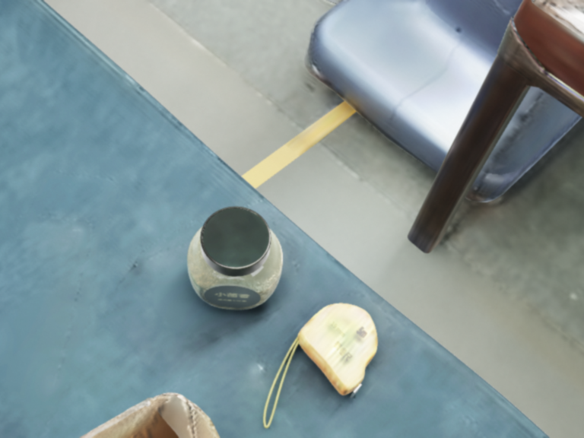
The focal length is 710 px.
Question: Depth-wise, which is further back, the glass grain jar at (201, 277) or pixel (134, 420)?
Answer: Of the glass grain jar at (201, 277) and pixel (134, 420), the one sitting further away is the glass grain jar at (201, 277).

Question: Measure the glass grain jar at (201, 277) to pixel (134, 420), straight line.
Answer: Measured in 3D, the distance from the glass grain jar at (201, 277) to pixel (134, 420) is 169 mm.

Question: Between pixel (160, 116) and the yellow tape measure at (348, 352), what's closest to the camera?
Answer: Of pixel (160, 116) and the yellow tape measure at (348, 352), the lower depth value goes to the yellow tape measure at (348, 352).

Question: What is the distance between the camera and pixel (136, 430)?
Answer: Pixel (136, 430) lies at roughly 550 mm from the camera.

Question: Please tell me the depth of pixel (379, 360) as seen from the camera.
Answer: The scene depth at pixel (379, 360) is 709 mm.

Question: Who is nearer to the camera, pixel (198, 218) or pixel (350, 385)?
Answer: Between pixel (350, 385) and pixel (198, 218), the nearer to the camera turns out to be pixel (350, 385).

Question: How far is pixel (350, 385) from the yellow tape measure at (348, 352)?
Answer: The distance separating pixel (350, 385) and the yellow tape measure at (348, 352) is roughly 31 mm.

